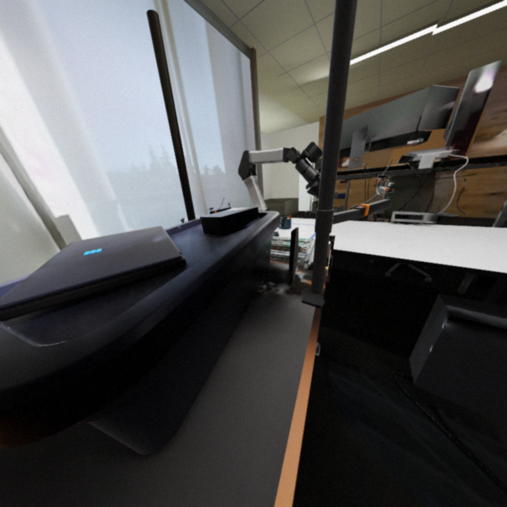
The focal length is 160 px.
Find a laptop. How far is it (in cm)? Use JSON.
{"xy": [84, 274], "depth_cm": 24.0}
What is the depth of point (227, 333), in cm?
35.5
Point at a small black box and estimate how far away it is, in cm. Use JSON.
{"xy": [219, 224], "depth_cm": 43.6}
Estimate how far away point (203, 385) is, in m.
0.292
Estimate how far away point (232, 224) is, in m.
0.455
